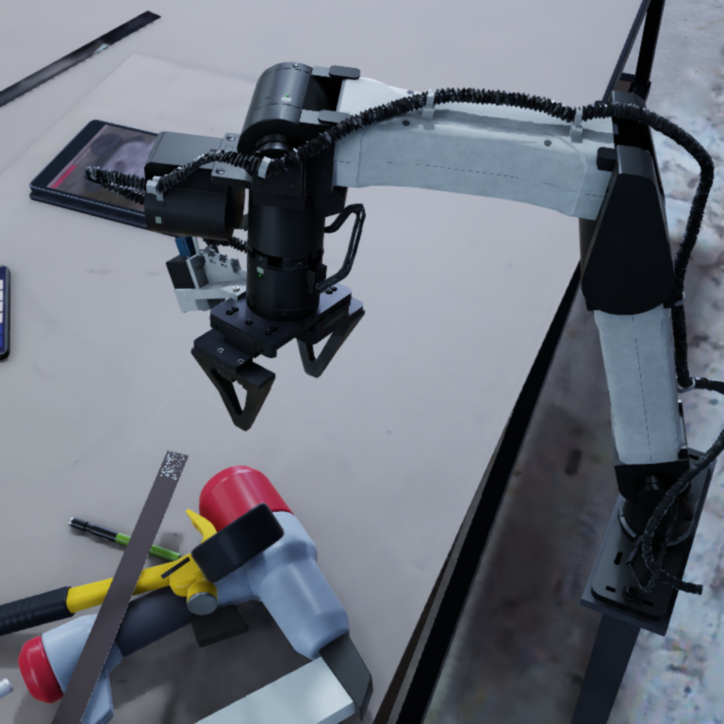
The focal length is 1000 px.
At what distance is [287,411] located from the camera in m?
1.11

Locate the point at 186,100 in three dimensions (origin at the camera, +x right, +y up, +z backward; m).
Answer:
(-0.265, 0.394, -1.514)

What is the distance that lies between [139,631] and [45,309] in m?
0.50

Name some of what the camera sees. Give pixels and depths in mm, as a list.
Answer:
- long black straightedge (19,86): 1564 mm
- long brownish-grey ruler (112,601): 887 mm

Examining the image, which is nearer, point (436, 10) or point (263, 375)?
point (263, 375)

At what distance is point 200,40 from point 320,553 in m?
0.99

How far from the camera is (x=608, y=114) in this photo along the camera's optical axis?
64.6 centimetres

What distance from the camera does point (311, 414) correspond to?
1104 mm

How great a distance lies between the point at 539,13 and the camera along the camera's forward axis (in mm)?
1645

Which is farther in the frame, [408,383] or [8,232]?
[8,232]

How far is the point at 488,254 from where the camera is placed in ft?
4.14

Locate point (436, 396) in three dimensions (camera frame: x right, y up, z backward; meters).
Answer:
(0.083, -0.038, -1.113)

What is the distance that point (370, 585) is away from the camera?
3.157ft

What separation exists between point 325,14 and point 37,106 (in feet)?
1.62

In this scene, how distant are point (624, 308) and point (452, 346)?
1.508ft

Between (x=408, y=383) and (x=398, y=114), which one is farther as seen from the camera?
(x=408, y=383)

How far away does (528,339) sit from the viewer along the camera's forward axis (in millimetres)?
1163

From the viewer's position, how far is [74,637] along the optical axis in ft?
2.85
